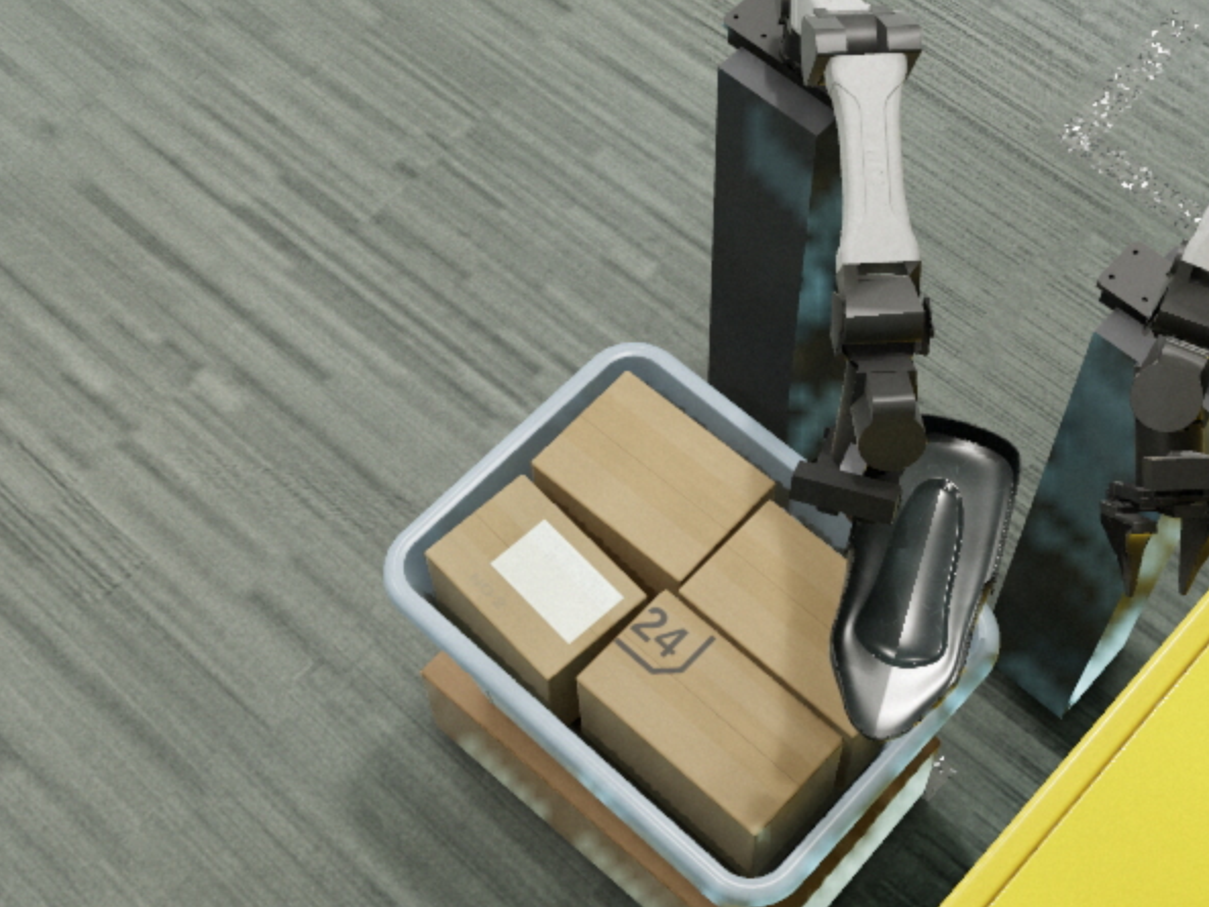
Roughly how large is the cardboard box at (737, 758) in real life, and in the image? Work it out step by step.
Actual size ~ 29.1 cm
Opposite edges: (610, 644), (807, 820)
Apparent size = sqrt((807 - 610)**2 + (820 - 644)**2) = 264 px
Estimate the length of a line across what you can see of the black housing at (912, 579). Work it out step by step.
Actual size ~ 13.1 cm
Opposite edges: (846, 563), (986, 598)
Apparent size = sqrt((986 - 846)**2 + (598 - 563)**2) = 144 px
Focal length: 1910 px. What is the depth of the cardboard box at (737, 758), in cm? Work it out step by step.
Distance = focal length * actual size / apparent size = 1910 * 29.1 / 264 = 210.5 cm
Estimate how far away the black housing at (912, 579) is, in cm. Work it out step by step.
Distance = focal length * actual size / apparent size = 1910 * 13.1 / 144 = 173.8 cm
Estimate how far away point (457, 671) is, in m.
2.399
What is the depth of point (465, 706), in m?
2.376
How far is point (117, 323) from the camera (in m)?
2.893
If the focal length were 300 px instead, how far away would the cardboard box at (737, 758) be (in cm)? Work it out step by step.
Distance = focal length * actual size / apparent size = 300 * 29.1 / 264 = 33.1 cm
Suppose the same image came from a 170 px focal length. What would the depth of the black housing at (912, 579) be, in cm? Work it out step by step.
Distance = focal length * actual size / apparent size = 170 * 13.1 / 144 = 15.5 cm
